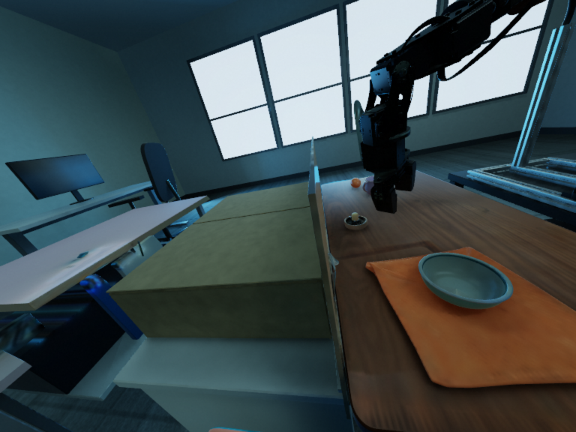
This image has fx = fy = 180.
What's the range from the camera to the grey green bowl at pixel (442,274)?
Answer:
21.5 centimetres.
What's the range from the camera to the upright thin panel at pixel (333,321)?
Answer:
14.0 centimetres.
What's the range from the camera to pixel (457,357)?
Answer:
14.7 centimetres.
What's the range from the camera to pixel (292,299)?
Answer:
25.9 centimetres.
